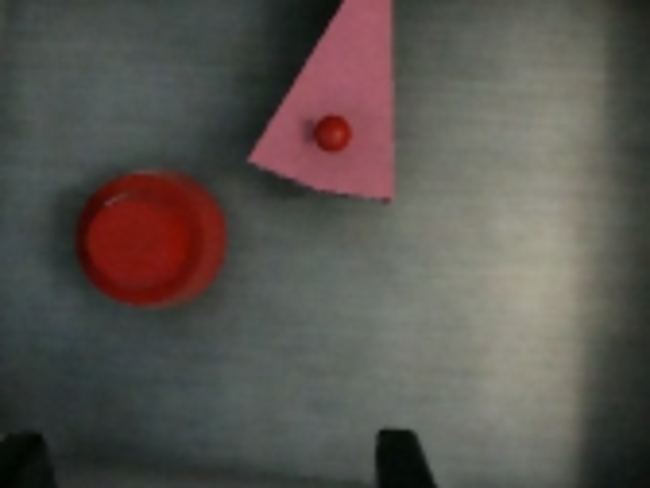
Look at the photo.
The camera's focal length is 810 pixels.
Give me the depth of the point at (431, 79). About 0.195 meters.
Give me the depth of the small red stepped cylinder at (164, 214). About 0.173 meters.
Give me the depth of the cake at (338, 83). About 0.170 meters.
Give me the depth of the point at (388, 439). About 0.113 meters.
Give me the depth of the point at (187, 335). About 0.198 meters.
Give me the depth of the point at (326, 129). About 0.164 meters.
